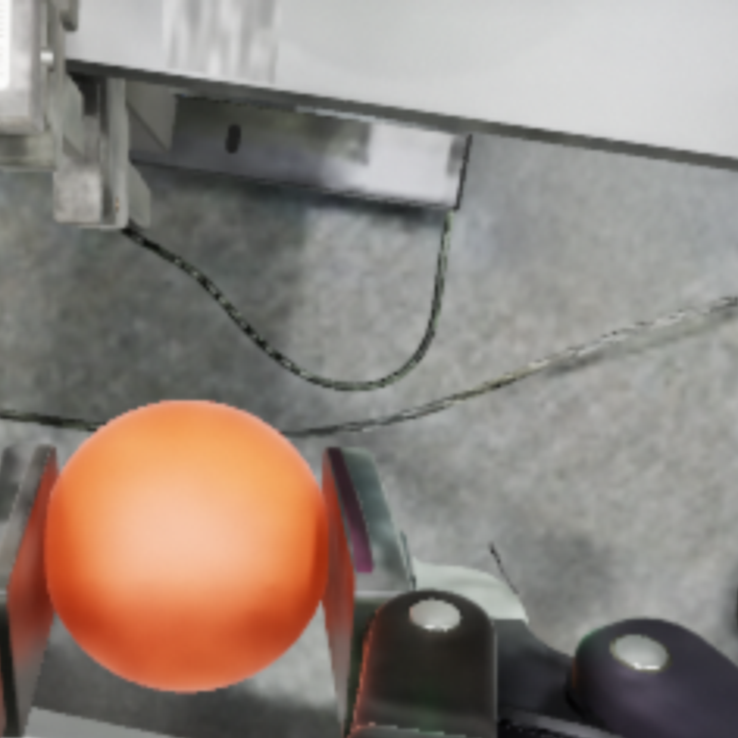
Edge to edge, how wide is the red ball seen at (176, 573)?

3.6 centimeters

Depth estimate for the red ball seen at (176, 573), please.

12.5 centimeters

